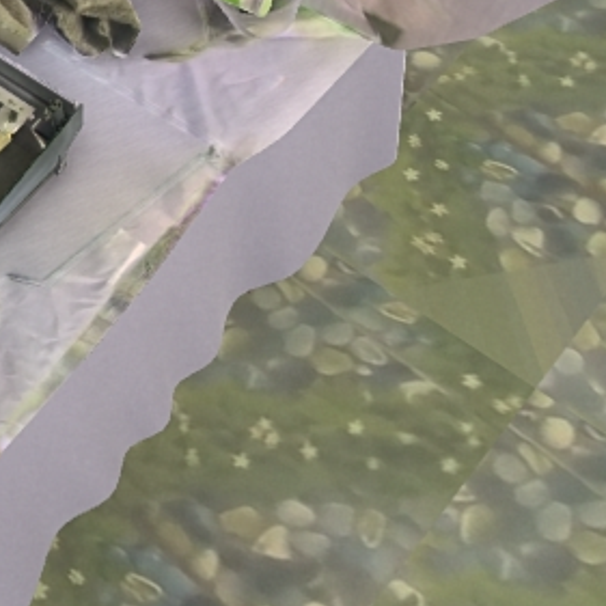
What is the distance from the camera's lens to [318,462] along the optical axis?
1.44 metres

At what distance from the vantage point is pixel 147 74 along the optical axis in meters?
0.98

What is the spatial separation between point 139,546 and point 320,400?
1.011 ft

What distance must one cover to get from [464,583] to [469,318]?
36.4cm

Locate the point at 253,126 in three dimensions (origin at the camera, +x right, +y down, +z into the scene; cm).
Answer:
(-4.4, -15.7, 95.2)

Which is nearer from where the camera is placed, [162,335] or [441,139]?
[162,335]

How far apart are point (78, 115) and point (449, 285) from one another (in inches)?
30.93

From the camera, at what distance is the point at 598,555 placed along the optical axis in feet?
4.54

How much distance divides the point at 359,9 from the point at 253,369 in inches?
25.60

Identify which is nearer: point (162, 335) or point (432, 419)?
point (162, 335)

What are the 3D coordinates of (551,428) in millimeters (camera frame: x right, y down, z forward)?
(320, 161, 1461)

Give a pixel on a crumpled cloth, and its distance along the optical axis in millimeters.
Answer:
[11, 18], 1001 millimeters

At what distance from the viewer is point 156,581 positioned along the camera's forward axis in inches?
53.74

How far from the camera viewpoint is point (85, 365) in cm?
86.8

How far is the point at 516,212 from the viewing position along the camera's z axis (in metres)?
1.62

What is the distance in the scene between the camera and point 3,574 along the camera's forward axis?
0.94 m

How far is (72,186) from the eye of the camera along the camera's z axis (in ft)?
3.05
